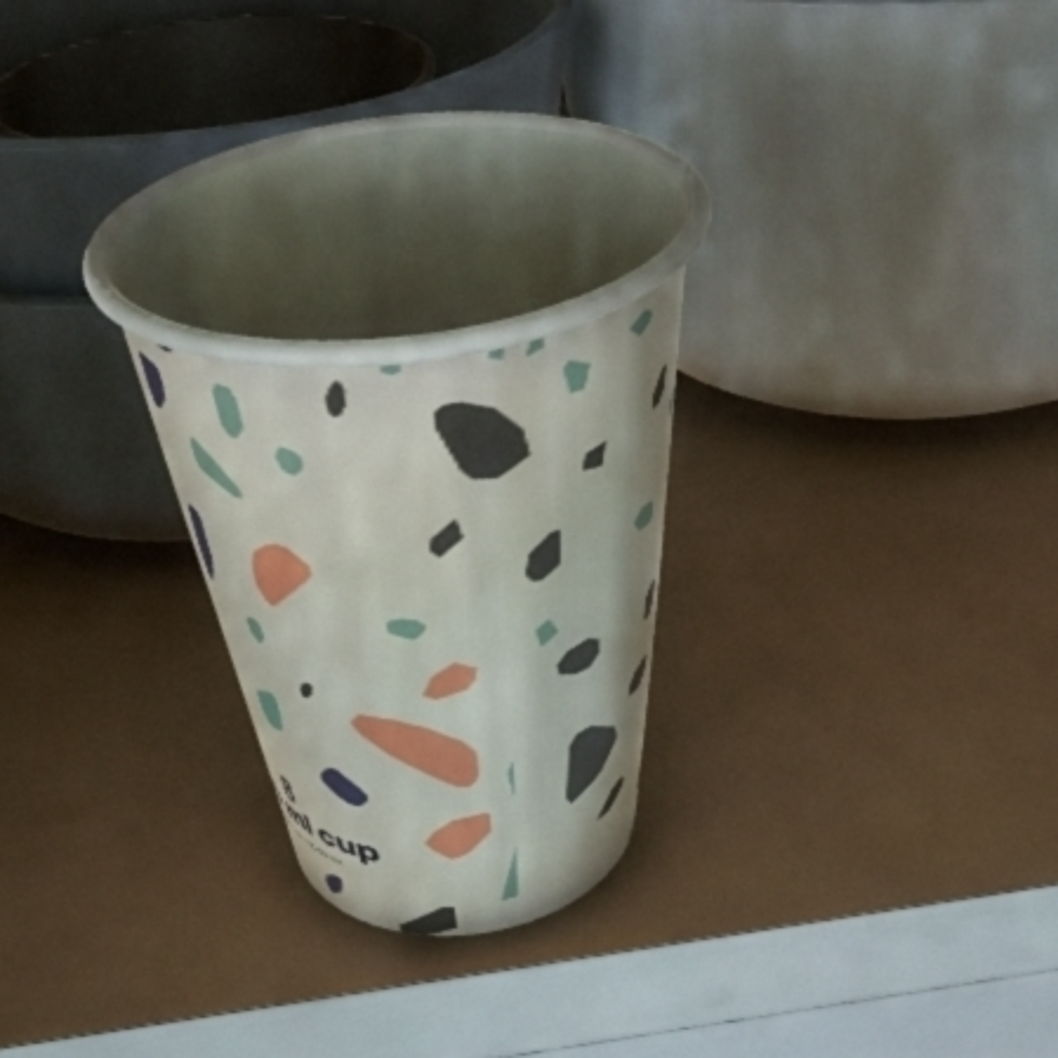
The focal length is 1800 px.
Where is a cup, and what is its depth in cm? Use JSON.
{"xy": [458, 722], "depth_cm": 25.9}
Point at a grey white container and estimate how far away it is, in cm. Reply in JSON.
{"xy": [920, 229], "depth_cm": 37.7}
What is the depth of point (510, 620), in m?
0.250
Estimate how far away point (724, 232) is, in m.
0.396
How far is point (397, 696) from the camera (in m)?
0.256
